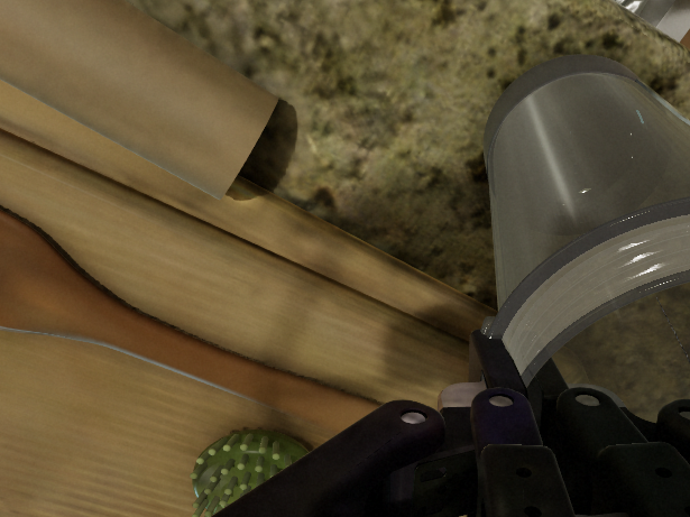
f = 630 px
> Please report the up or down distance, in the wrist camera image, between the gripper's pointing line and the brown tube near (147, 90). Report lengths in mm.
up by 71
> How far to the side of the end effector does the brown tube near (147, 90) lie, in mm?
left by 115
> How far should I advance the hand so its fingertips are level with the brown tube near (147, 90), in mm? Just the number.
72
